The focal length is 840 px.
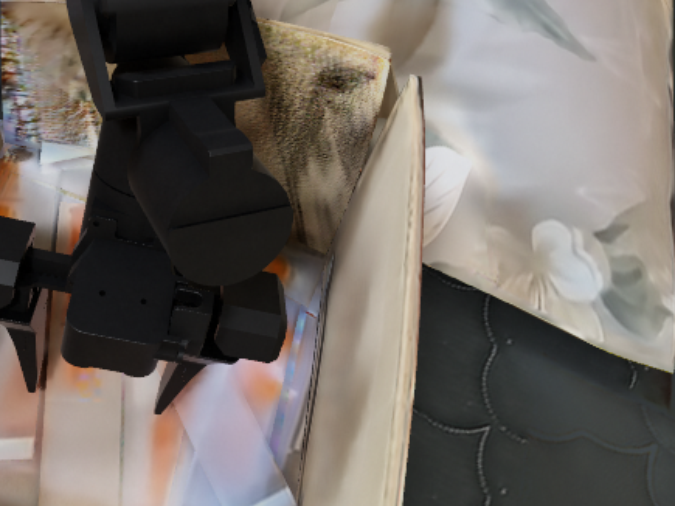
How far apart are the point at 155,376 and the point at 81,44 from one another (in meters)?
0.245

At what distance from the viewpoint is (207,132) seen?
1.134 feet

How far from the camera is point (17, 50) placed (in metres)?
0.512

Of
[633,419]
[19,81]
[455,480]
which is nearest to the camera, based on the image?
[19,81]

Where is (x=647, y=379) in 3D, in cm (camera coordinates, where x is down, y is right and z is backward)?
(10.0, 24.4, -68.1)

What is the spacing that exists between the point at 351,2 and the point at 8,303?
34.0 centimetres

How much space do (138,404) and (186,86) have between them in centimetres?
24.2

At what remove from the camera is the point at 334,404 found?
0.499 meters

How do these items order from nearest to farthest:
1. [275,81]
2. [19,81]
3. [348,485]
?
[348,485]
[275,81]
[19,81]

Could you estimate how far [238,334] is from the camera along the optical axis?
461mm

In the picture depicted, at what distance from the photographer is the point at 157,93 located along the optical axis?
0.369 meters

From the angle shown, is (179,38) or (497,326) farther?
(497,326)

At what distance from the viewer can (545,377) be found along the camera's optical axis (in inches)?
25.71

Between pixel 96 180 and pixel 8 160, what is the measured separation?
19.7cm

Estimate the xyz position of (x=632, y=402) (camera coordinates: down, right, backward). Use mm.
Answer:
(116, 227, -666)

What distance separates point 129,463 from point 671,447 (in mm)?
408

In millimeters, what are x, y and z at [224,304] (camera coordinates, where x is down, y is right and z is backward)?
(28, -62, -460)

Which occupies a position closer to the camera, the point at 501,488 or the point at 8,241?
the point at 8,241

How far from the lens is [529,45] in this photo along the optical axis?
1.992 ft

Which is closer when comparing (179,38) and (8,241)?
(179,38)

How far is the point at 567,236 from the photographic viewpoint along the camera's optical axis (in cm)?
61.1

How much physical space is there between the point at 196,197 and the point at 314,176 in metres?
0.232

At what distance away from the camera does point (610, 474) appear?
0.632 meters
